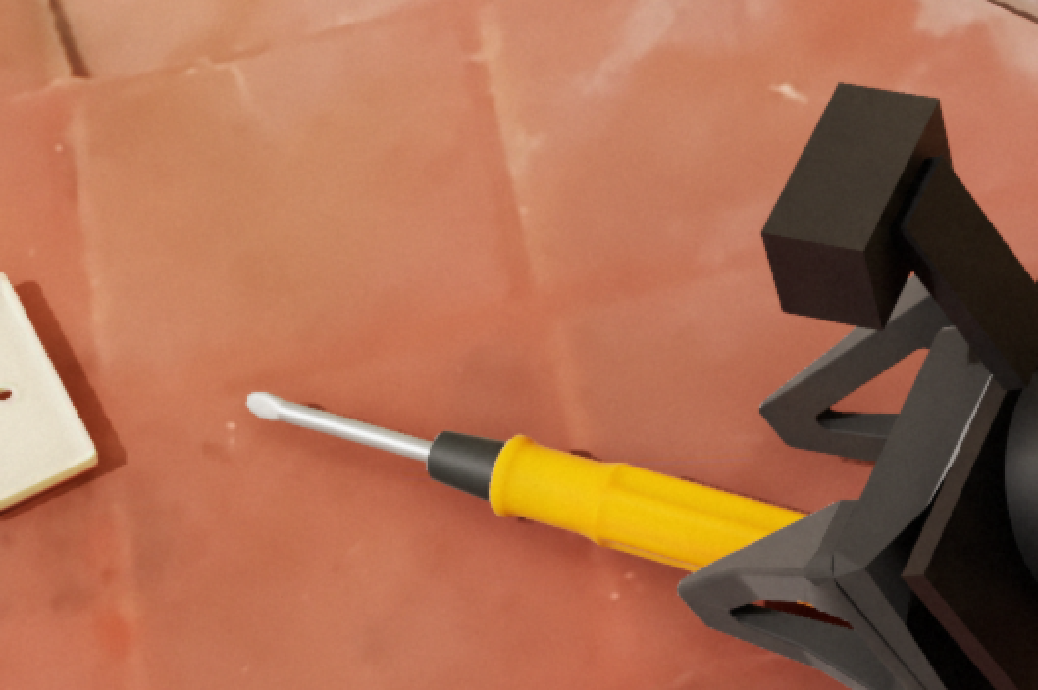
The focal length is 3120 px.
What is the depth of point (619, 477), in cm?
74.9
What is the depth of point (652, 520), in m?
0.743
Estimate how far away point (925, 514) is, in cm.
65.3
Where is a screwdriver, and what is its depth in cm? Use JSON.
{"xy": [522, 471], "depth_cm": 75.4}
